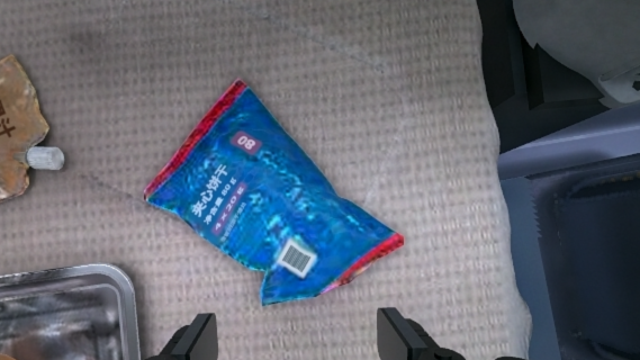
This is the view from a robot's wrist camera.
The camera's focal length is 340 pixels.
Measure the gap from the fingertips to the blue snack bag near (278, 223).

12.3 cm, roughly.

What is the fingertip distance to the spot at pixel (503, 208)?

About 23.0 cm.

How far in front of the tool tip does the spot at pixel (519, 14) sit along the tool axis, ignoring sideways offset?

Around 16.0 cm forward.

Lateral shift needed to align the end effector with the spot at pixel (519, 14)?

Should be 18.2 cm to the right.

